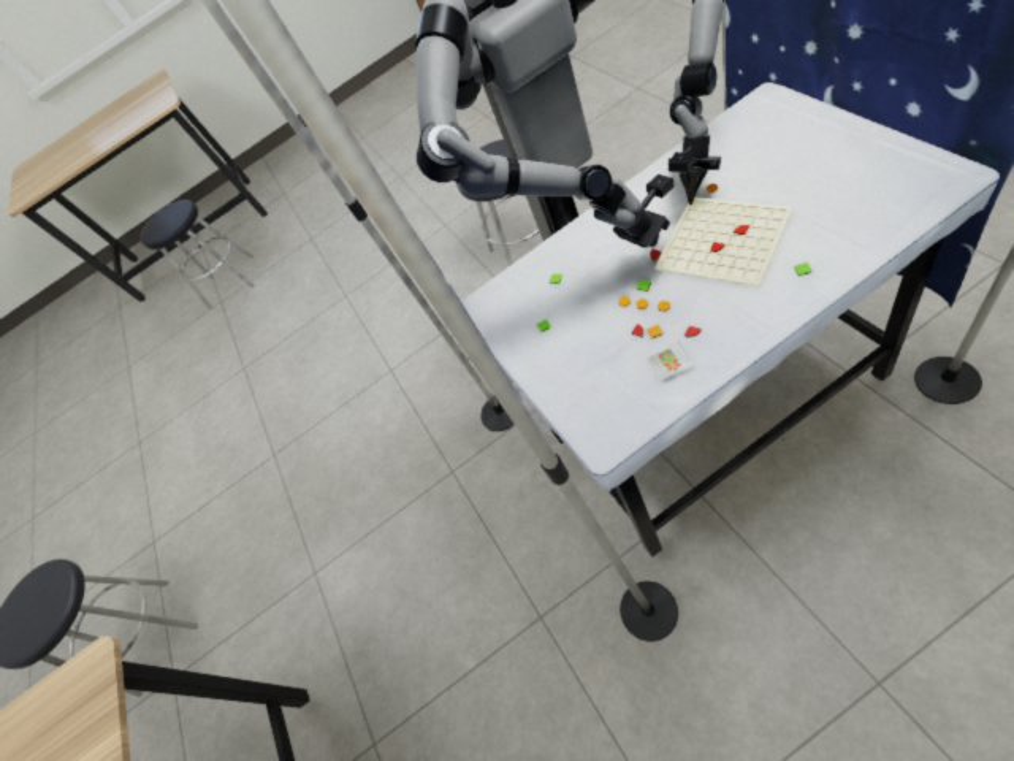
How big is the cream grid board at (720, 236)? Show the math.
True size ≈ 22.0 cm
Opposite edges: (674, 229), (776, 246)
Size in pixels = √((776 − 674)² + (246 − 229)²) = 103 px
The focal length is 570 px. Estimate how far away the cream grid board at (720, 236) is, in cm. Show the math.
Depth = focal length × true size ÷ size in pixels = 570 × 22.0 ÷ 103 = 121.7 cm
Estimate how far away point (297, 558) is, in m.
2.076
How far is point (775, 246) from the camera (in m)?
1.182
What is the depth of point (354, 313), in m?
2.697
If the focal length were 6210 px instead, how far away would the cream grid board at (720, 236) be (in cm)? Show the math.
Depth = focal length × true size ÷ size in pixels = 6210 × 22.0 ÷ 103 = 1326.4 cm
